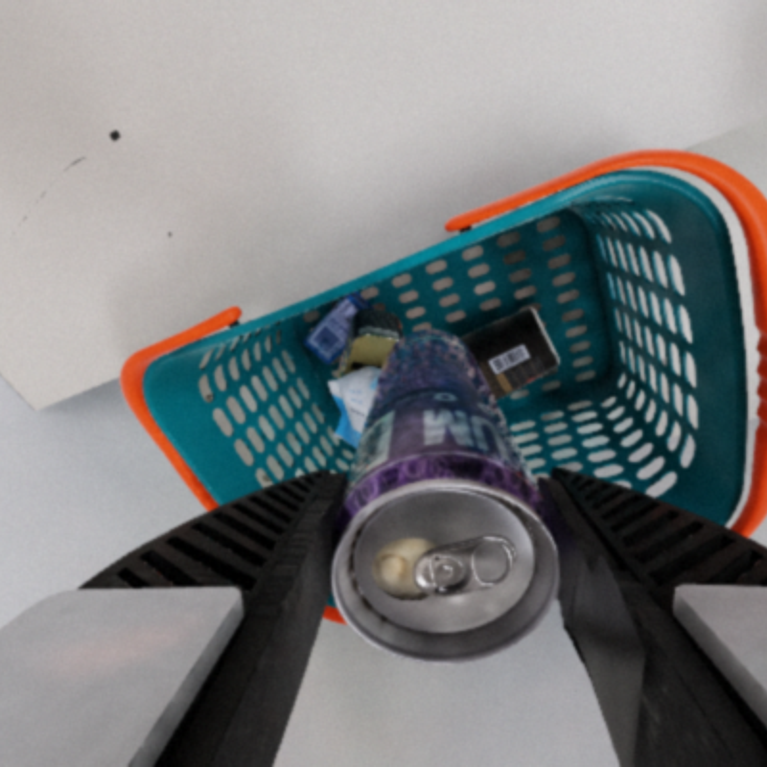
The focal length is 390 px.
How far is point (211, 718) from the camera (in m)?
0.047
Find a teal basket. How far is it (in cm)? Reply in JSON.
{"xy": [162, 386], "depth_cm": 26.6}
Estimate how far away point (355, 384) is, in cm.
34.6
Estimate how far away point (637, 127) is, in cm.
20.1
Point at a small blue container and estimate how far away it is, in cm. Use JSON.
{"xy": [332, 332], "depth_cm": 41.0}
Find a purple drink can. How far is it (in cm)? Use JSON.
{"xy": [432, 514], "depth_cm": 8.8}
